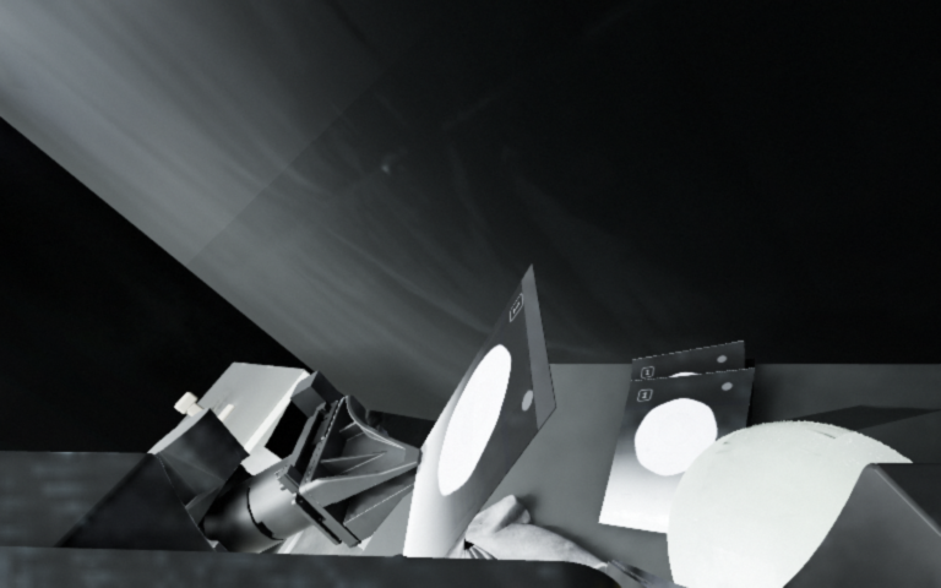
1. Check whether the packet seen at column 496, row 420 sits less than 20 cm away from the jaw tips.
yep
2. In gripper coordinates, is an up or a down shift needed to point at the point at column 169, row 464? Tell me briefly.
It's down in the gripper's frame.
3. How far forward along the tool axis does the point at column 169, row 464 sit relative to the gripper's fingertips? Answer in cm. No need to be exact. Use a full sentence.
Counting only the direction the gripper points, the point at column 169, row 464 is ahead of the jaw tips by 20 cm.
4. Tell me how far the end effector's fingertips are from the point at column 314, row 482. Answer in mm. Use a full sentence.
The Euclidean distance from the gripper fingertips to the point at column 314, row 482 is 254 mm.
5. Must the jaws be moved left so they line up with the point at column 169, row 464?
yep
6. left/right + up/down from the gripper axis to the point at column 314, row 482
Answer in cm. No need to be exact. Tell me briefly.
Shift 13 cm to the left and 13 cm down.
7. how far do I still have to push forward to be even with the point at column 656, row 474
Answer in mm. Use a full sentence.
Along the tool axis, the point at column 656, row 474 sits beyond the tool tip by 327 mm.
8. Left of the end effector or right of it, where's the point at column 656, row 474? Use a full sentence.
To reach the point at column 656, row 474, the hand has to go right.
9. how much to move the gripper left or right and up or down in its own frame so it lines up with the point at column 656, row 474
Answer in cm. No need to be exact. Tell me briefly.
Shift 15 cm to the right and 24 cm down.
